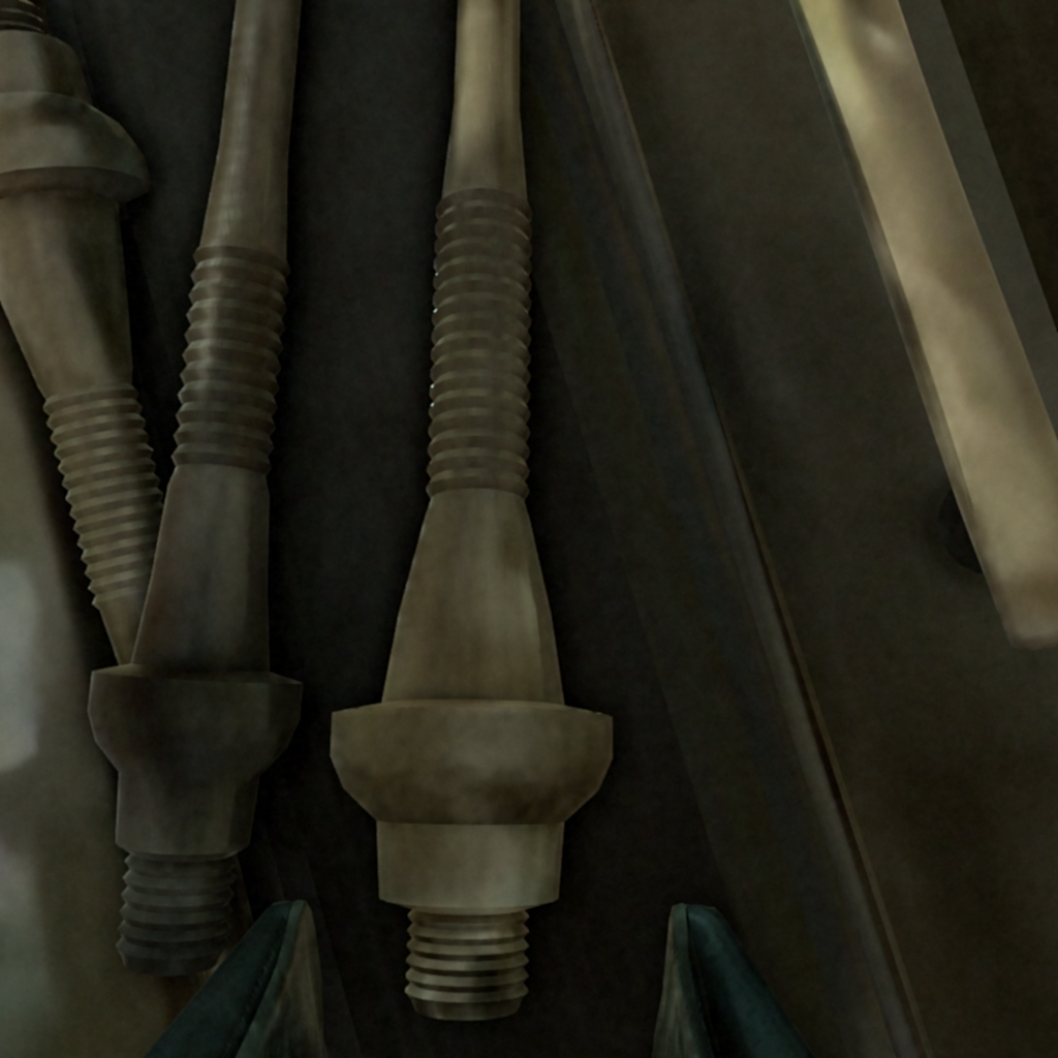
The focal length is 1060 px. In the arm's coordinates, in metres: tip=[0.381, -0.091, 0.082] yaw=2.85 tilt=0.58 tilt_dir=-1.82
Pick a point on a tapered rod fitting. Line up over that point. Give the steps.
Tapered rod fitting: pixel (466, 706)
Spot straight below the gripper: (486, 953)
Error right in the picture ≈ -0.002 m
Error up in the picture ≈ 0.023 m
Picture right, in the arm's axes = (cos(yaw), sin(yaw)) = (cos(2.85), sin(2.85)) = (-0.958, 0.287)
Picture up, in the arm's axes = (-sin(yaw), cos(yaw)) = (-0.287, -0.958)
Move = error right × picture right + error up × picture up = -0.002 × (-0.958, 0.287) + 0.023 × (-0.287, -0.958) = (-0.005, -0.023) m
Target = tip + move = (0.381, -0.091) + (-0.005, -0.023) = (0.376, -0.114) m
Distance to move = √((-0.005)² + (-0.023)²) = 0.024 m
Lined up to begin with (within 0.02 m)? 0.024 ≥ 0.02, so no
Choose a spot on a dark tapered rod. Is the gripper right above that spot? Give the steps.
Dark tapered rod: pixel (204, 673)
Spot straight below the gripper: (486, 953)
Error right in the picture ≈ -0.028 m
Error up in the picture ≈ 0.025 m
Picture right, in the arm's axes = (cos(yaw), sin(yaw)) = (cos(2.85), sin(2.85)) = (-0.958, 0.287)
Picture up, in the arm's axes = (-sin(yaw), cos(yaw)) = (-0.287, -0.958)
Move = error right × picture right + error up × picture up = -0.028 × (-0.958, 0.287) + 0.025 × (-0.287, -0.958) = (0.020, -0.032) m
Target = tip + move = (0.381, -0.091) + (0.020, -0.032) = (0.401, -0.123) m
Distance to move = √(0.020² + (-0.032)²) = 0.038 m
Lined up (within 0.02 m)? 0.038 ≥ 0.02, so no
